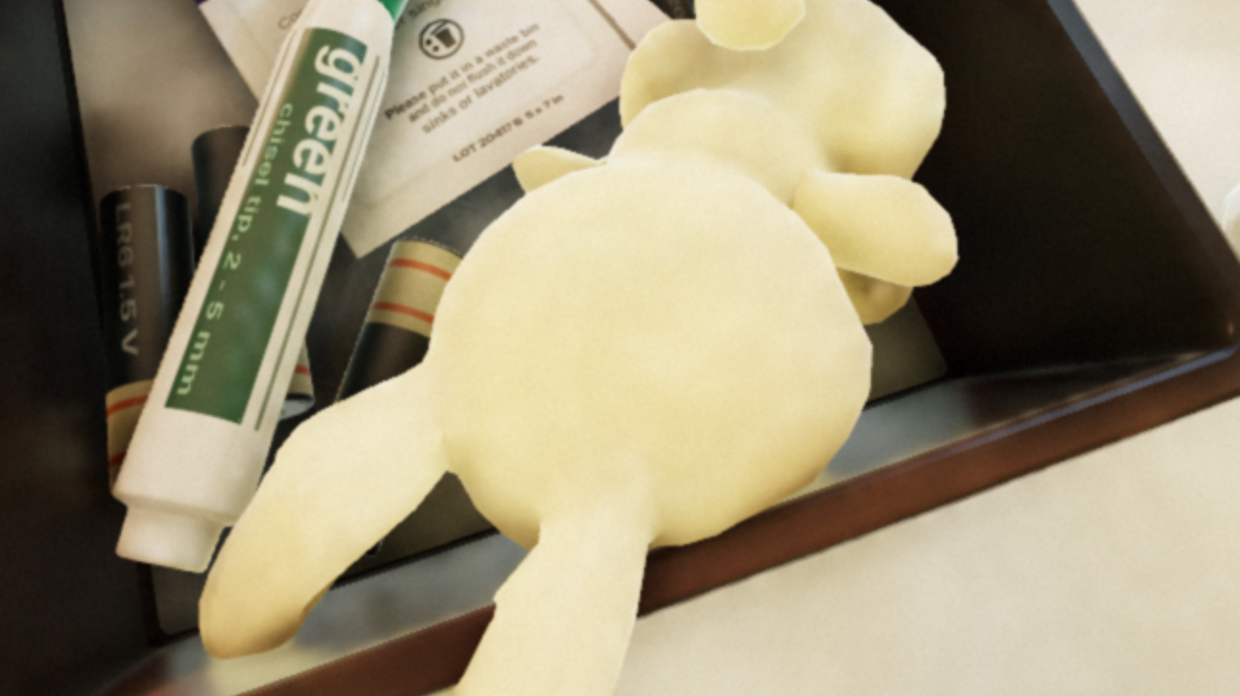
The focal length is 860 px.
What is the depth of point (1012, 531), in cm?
15.0
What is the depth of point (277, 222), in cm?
12.3
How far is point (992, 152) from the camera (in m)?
0.14
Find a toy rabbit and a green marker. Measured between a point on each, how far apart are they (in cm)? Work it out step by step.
Toy rabbit: at (687, 245), depth ≈ 9.6 cm
Green marker: at (260, 310), depth ≈ 11.8 cm
Difference across the image ≈ 5.6 cm
Depth difference = 11.8 - 9.6 = 2.2 cm
Straight-line distance = √(difference across the image² + depth difference²) = √(5.6² + 2.2²) = 6.0 cm
